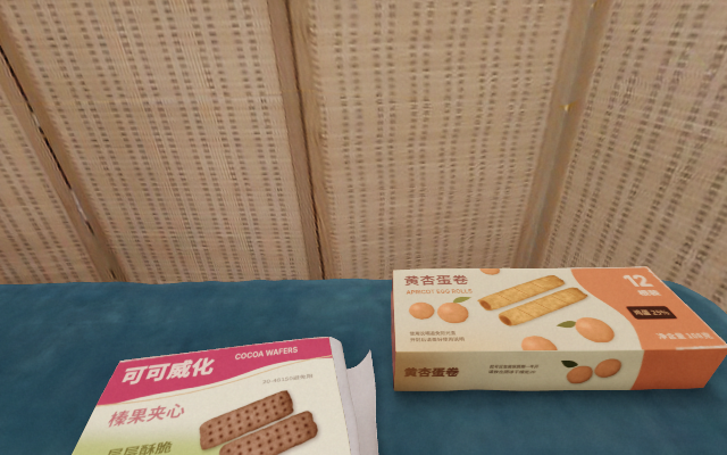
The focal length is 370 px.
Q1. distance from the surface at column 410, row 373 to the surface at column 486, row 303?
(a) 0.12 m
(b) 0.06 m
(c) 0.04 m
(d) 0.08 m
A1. d

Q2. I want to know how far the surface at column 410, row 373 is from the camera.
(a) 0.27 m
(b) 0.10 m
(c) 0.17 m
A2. a

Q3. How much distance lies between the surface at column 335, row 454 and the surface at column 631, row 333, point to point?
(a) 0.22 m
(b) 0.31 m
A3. a

